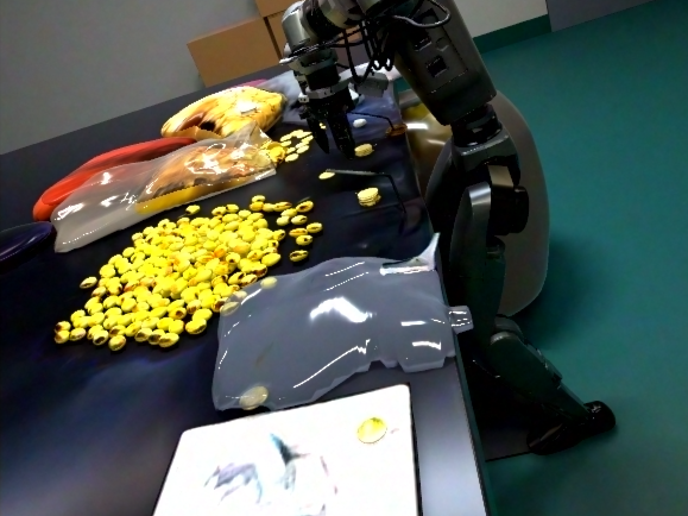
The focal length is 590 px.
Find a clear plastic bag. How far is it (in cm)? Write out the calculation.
Location: (322, 309)
Edge pixels: (216, 358), (443, 297)
Size in pixels = √((443 - 216)² + (358 - 297)²) = 235 px
Actual size ≈ 25.7 cm
Distance = focal length × actual size / size in pixels = 590 × 25.7 / 235 = 64.5 cm
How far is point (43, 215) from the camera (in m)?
1.414
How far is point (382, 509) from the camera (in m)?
0.454
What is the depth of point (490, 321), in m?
1.146
